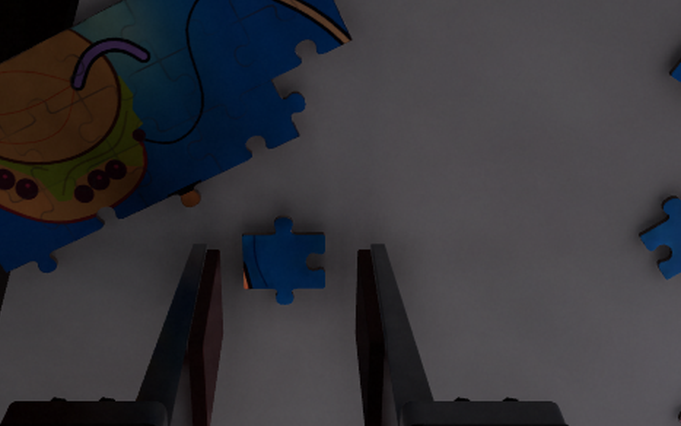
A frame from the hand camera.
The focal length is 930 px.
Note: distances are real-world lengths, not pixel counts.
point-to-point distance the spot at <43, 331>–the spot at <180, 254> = 4.3 centimetres
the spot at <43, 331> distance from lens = 23.5 centimetres
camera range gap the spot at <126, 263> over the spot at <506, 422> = 8.2 centimetres
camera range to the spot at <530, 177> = 22.3 centimetres
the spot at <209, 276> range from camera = 20.3 centimetres
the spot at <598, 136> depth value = 21.9 centimetres
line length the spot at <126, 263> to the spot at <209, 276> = 3.5 centimetres
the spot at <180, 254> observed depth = 22.7 centimetres
